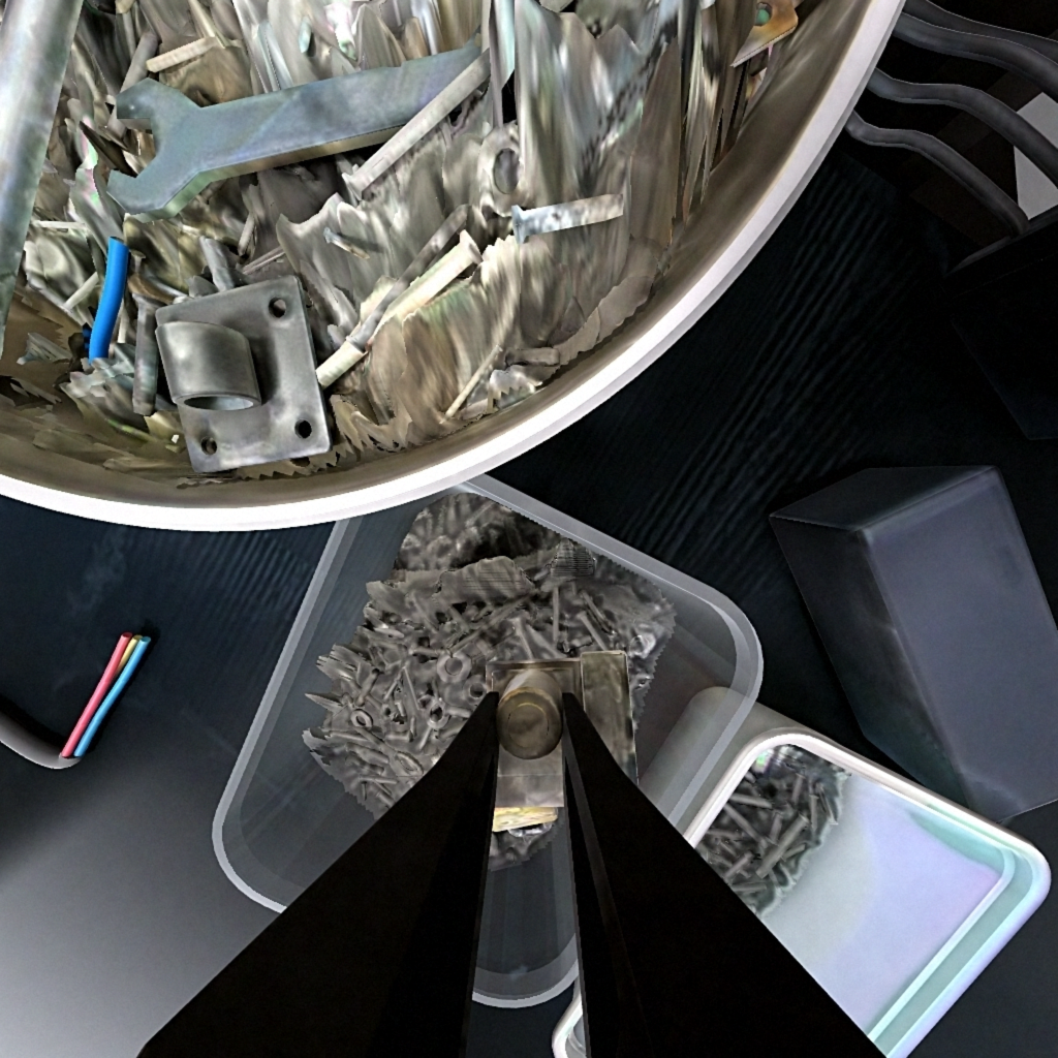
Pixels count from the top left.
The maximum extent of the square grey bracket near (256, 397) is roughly 3.6 centimeters.
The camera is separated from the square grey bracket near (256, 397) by 7.6 centimeters.
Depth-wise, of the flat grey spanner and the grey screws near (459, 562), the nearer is the flat grey spanner.
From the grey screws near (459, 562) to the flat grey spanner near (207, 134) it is 13.7 centimeters.
